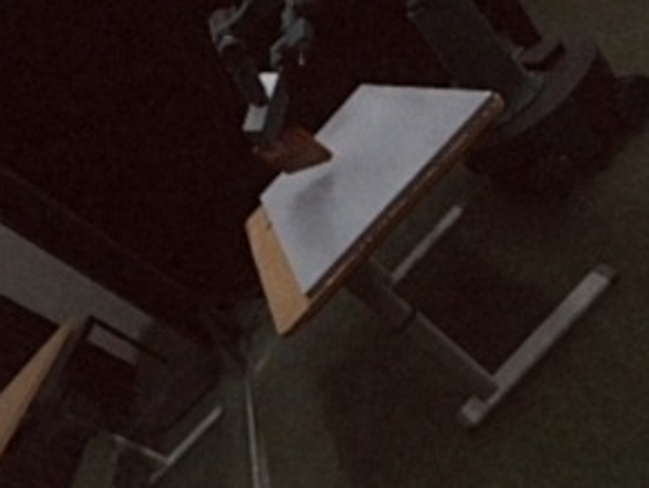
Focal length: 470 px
Does point (95, 271) lie farther from the camera than the white board at (388, 144)? Return a boolean.
Answer:
true
Estimate depth: point (558, 475).
Answer:
89 cm
which one is more distant point (547, 25) or point (591, 106)
Answer:
point (547, 25)
Say the depth of point (567, 45).
Answer:
142 cm
Of point (603, 254) and point (585, 186), which lies nearer to the camera?
Answer:
point (603, 254)
